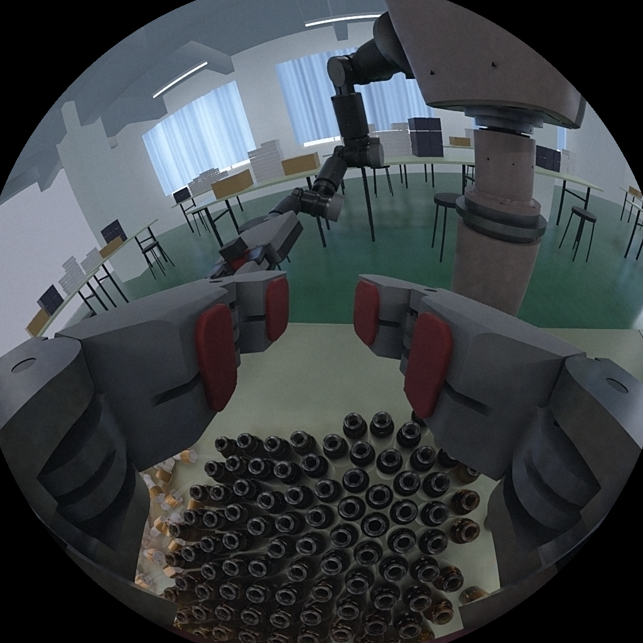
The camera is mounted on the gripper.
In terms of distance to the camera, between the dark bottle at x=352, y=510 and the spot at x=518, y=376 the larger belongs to the dark bottle at x=352, y=510.
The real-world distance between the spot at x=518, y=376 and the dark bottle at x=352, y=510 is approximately 7 inches.
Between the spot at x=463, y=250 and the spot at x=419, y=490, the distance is 14 inches.
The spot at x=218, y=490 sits 7 inches from the camera.
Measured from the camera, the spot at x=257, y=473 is 7 inches away.
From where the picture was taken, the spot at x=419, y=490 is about 6 inches away.
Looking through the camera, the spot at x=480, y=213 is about 11 inches away.
